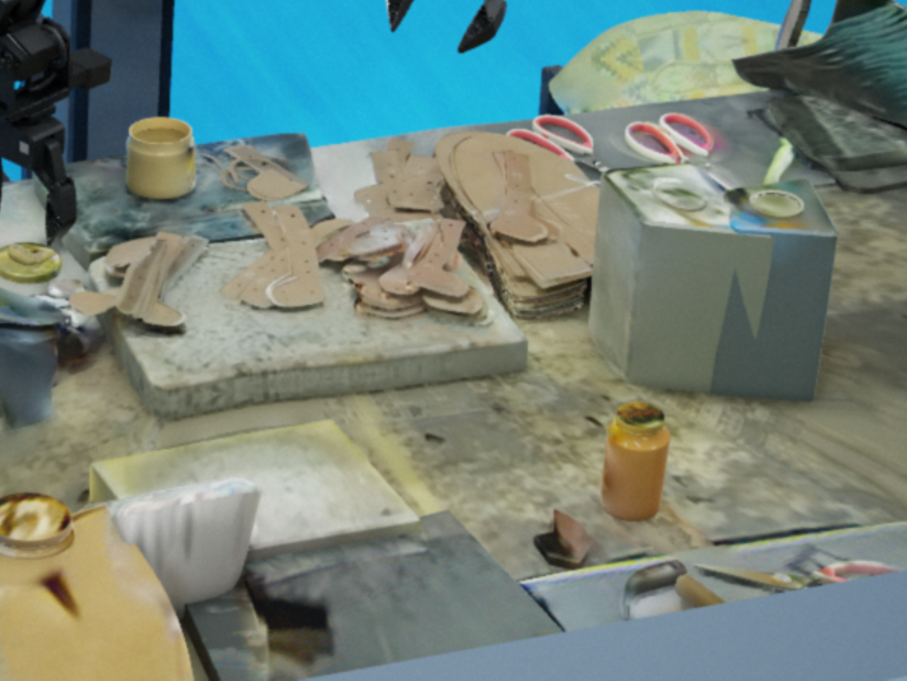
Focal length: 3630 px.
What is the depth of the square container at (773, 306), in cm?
428.5
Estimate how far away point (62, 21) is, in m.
4.931
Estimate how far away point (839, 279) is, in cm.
453.7
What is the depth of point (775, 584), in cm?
389.8
